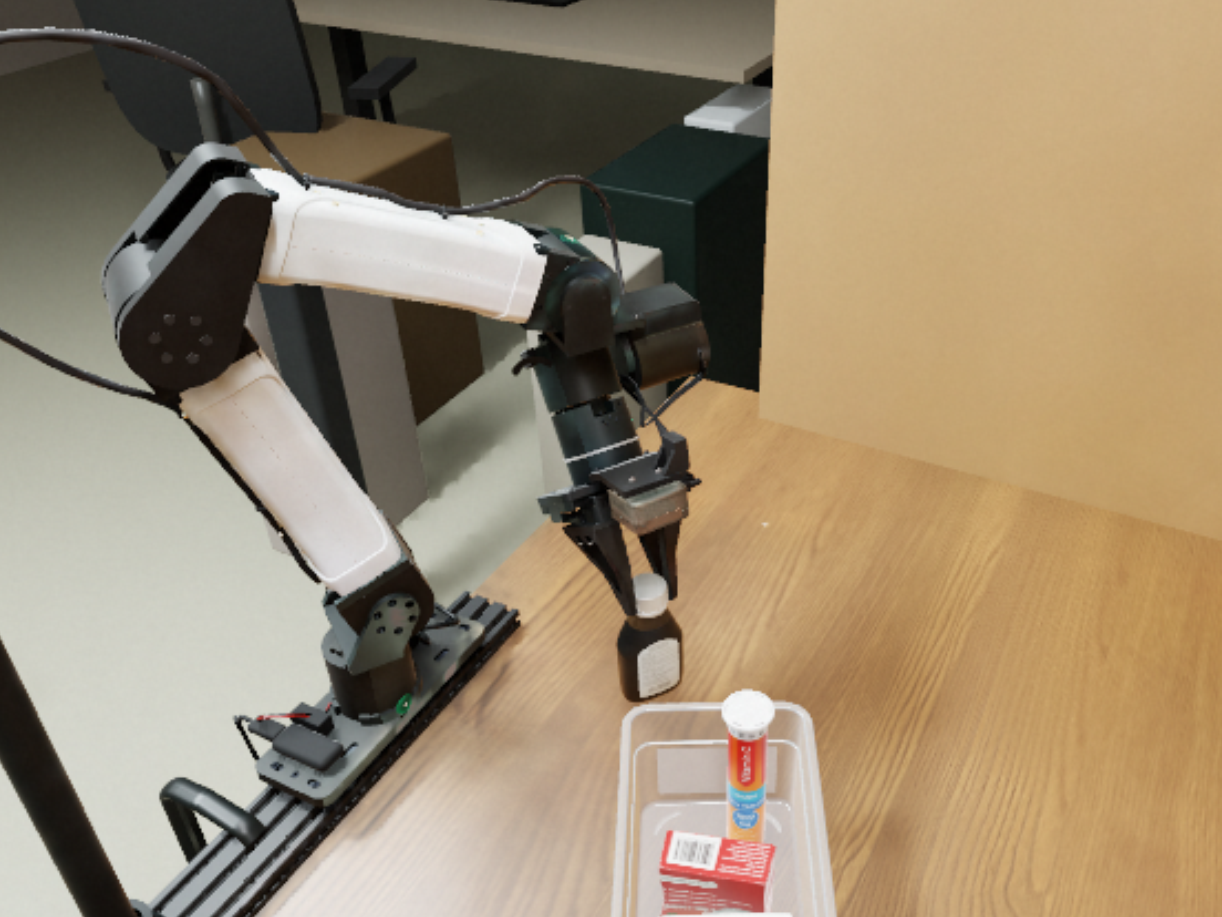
Question: Teleop here, how wide is the black bottle at 651,647 so I can set the jaws? No need to be exact. Say it as you would aloud.
Answer: two inches

Question: The orange tube at 756,747 to the black bottle at 651,647, how far? No need to be exact. Say it as you would aloud.
Answer: six inches

